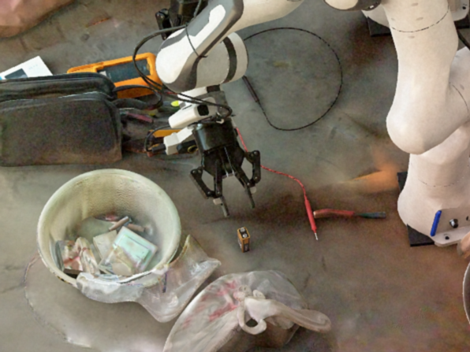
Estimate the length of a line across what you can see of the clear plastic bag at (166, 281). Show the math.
Physical size ≈ 22.4 cm
Edges: (107, 303), (220, 263)
Size in pixels = √((220 - 107)² + (303 - 263)²) = 120 px
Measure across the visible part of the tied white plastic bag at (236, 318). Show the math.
Physical size ≈ 27.2 cm
Edges: (164, 347), (301, 293)
Size in pixels = √((301 - 164)² + (347 - 293)²) = 147 px
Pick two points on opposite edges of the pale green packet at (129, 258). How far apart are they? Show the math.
Physical size ≈ 7.8 cm
Edges: (109, 246), (145, 268)
Size in pixels = √((145 - 109)² + (268 - 246)²) = 42 px
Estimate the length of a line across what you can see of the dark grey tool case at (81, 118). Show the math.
Physical size ≈ 18.0 cm
Edges: (80, 72), (82, 164)
Size in pixels = √((82 - 80)² + (164 - 72)²) = 92 px
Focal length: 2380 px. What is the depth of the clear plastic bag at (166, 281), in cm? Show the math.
Distance from the camera = focal length · physical size / size in pixels = 2380 · 22.4 / 120 = 444.3 cm
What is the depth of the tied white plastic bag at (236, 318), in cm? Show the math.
Distance from the camera = focal length · physical size / size in pixels = 2380 · 27.2 / 147 = 440.4 cm
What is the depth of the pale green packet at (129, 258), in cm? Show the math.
Distance from the camera = focal length · physical size / size in pixels = 2380 · 7.8 / 42 = 442.0 cm
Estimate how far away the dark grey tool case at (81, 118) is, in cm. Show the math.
Distance from the camera = focal length · physical size / size in pixels = 2380 · 18.0 / 92 = 465.7 cm
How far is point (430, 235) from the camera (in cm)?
449.9
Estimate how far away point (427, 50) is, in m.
4.149
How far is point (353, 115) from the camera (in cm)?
468.5
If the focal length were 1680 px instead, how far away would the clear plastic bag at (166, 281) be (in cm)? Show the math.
Distance from the camera = focal length · physical size / size in pixels = 1680 · 22.4 / 120 = 313.6 cm
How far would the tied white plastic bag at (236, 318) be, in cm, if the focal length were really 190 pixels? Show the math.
Distance from the camera = focal length · physical size / size in pixels = 190 · 27.2 / 147 = 35.2 cm
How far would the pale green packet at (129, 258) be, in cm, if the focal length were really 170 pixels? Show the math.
Distance from the camera = focal length · physical size / size in pixels = 170 · 7.8 / 42 = 31.6 cm
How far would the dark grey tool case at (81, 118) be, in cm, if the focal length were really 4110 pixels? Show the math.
Distance from the camera = focal length · physical size / size in pixels = 4110 · 18.0 / 92 = 804.1 cm
